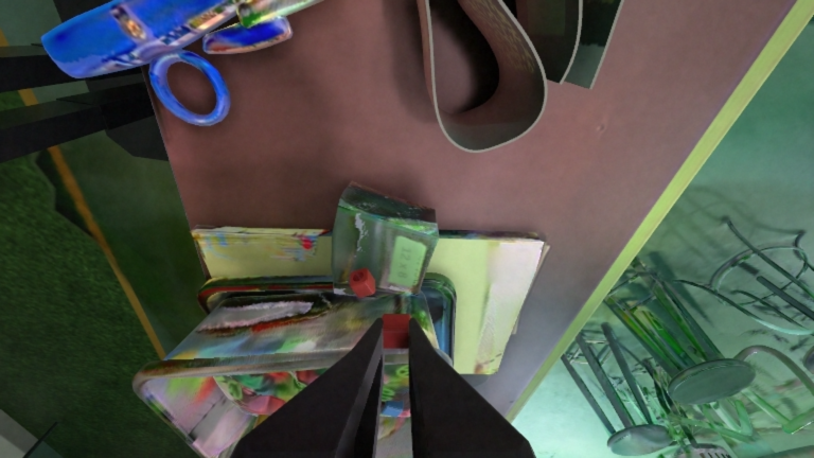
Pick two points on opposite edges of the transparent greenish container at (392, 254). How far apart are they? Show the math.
Actual size ~ 5.7 cm
Opposite edges: (331, 233), (428, 266)
Apparent size = sqrt((428 - 331)**2 + (266 - 233)**2) = 102 px
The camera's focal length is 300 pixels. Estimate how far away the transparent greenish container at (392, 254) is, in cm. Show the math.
Distance from the camera = focal length * actual size / apparent size = 300 * 5.7 / 102 = 16.8 cm
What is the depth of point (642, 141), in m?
0.16
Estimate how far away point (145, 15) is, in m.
0.12
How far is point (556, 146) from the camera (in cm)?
16.2
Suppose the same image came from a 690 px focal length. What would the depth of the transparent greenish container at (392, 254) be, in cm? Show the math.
Distance from the camera = focal length * actual size / apparent size = 690 * 5.7 / 102 = 38.6 cm
